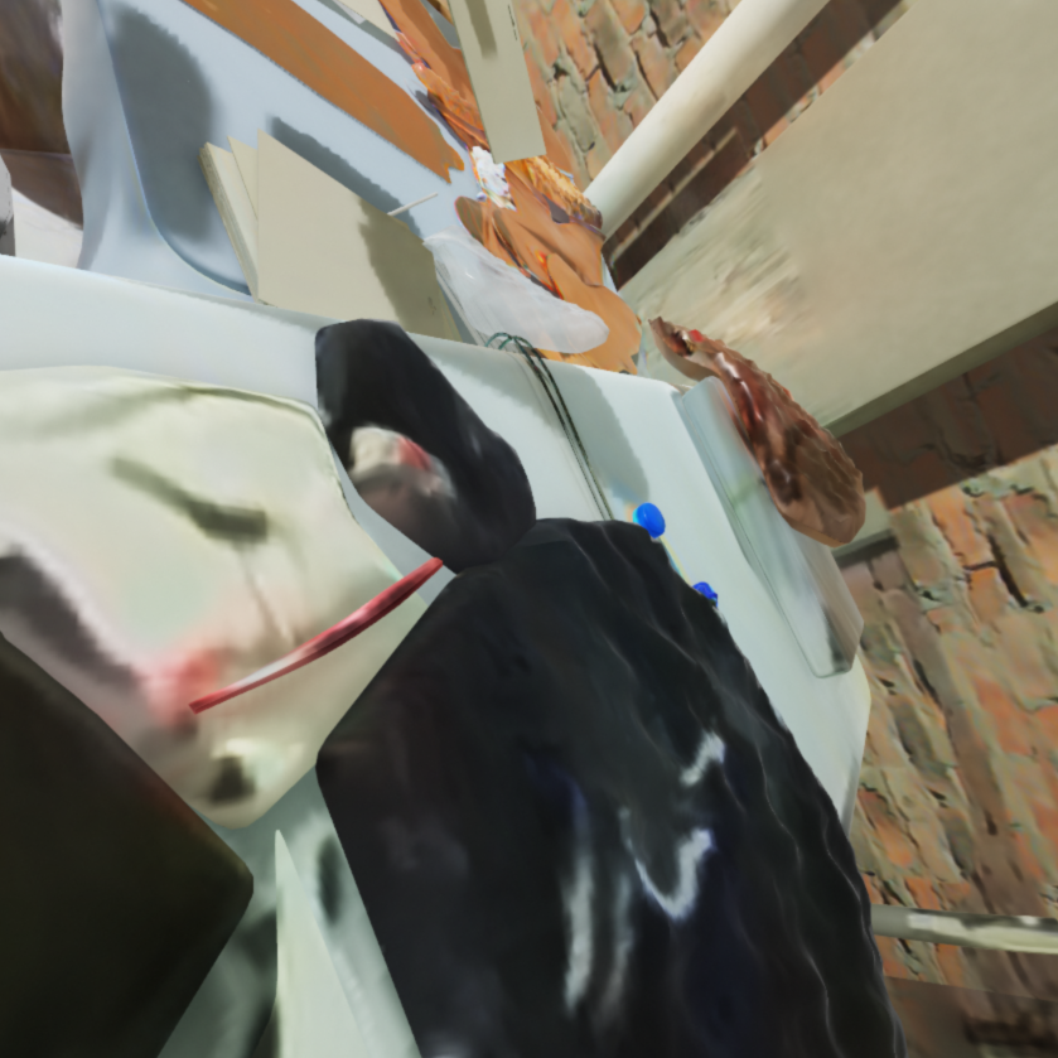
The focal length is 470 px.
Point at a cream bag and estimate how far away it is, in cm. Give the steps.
Location: (154, 565)
Opposite edges: (36, 663), (280, 394)
Size in pixels = √((280 - 36)² + (663 - 394)²) = 363 px
Physical size ≈ 11.6 cm
Depth = focal length · physical size / size in pixels = 470 · 11.6 / 363 = 15.0 cm
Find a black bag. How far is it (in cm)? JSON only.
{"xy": [661, 825], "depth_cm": 22.7}
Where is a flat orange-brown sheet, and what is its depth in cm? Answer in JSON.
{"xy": [269, 25], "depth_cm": 50.5}
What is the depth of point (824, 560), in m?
0.60
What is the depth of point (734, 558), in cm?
50.9
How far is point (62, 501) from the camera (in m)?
0.13
